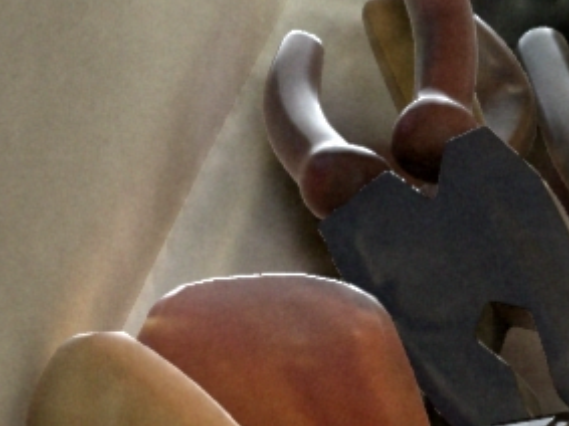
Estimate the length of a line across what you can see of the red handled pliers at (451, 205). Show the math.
Real size: about 4.6 cm
Opposite edges: (333, 261), (532, 167)
Size in pixels = sqrt((532 - 333)^2 + (261 - 167)^2) = 220 px
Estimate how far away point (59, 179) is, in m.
0.193
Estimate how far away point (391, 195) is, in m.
0.254
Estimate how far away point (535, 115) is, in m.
0.320
